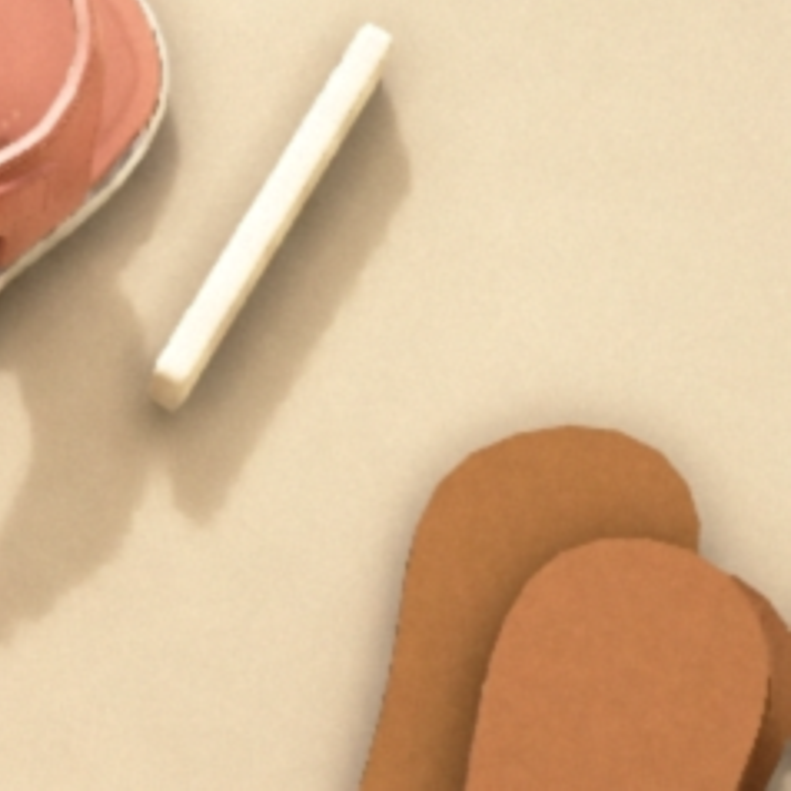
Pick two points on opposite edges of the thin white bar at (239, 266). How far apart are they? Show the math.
True size ≈ 8.5 cm
Edge pixels: (157, 401), (384, 30)
Apparent size = √((384 - 157)² + (401 - 30)²) = 435 px
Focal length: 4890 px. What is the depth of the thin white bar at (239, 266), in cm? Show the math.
Distance = focal length × true size / apparent size = 4890 × 8.5 / 435 = 95.6 cm
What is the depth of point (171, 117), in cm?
97.3
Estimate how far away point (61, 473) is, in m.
0.95
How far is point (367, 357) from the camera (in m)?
0.96
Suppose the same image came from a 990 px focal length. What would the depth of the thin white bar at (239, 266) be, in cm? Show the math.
Distance = focal length × true size / apparent size = 990 × 8.5 / 435 = 19.3 cm
